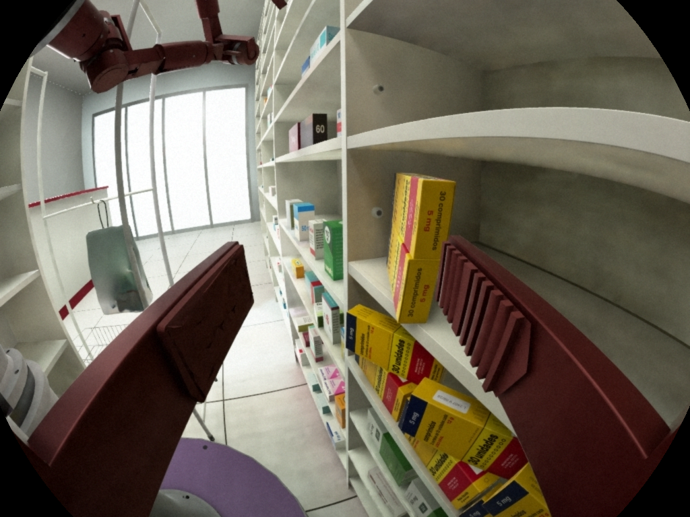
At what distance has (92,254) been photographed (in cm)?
43.4

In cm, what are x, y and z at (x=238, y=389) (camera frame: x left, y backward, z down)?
(46.8, -96.6, 57.4)

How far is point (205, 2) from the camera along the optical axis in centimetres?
33.6

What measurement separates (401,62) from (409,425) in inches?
14.81

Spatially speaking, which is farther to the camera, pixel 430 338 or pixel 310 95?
pixel 310 95

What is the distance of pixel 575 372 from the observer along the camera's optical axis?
0.023 m

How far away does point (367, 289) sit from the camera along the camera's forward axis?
0.261 m

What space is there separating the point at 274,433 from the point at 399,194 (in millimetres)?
942

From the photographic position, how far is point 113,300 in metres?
0.473

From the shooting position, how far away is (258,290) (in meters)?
1.855

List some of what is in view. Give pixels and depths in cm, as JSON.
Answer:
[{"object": "blue white box", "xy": [303, 209], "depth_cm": 60.0}, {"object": "white teal box", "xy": [331, 316], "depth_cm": 45.1}, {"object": "yellow medicine box", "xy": [414, 285], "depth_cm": 17.2}]

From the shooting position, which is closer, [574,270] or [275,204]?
[574,270]

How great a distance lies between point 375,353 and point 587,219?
0.290m

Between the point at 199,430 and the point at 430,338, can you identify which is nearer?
the point at 430,338

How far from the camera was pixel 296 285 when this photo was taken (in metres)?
0.717

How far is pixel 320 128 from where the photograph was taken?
0.398 meters

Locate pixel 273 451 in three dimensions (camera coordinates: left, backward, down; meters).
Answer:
(0.247, -0.701, 0.671)

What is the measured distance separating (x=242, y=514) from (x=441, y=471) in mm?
422
